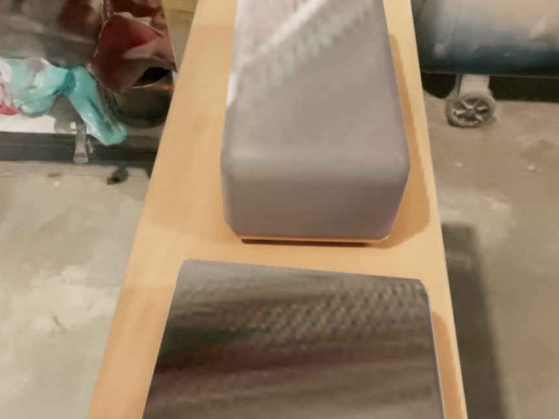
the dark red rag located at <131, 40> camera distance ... 106 cm
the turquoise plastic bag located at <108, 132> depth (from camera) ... 106 cm
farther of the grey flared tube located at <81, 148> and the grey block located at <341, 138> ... the grey flared tube
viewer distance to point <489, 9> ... 116 cm
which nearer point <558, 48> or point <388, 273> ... point <388, 273>
